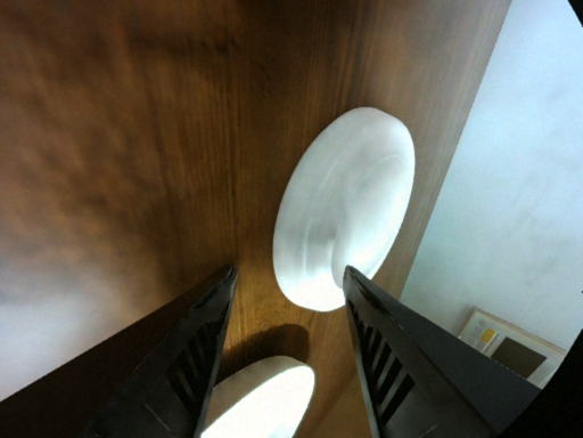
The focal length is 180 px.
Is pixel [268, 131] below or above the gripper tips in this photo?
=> above
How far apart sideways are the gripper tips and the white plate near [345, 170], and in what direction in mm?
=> 30 to the right
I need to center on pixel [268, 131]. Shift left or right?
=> left
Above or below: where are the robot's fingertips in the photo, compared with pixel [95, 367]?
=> above
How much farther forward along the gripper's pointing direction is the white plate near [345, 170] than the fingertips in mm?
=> 33
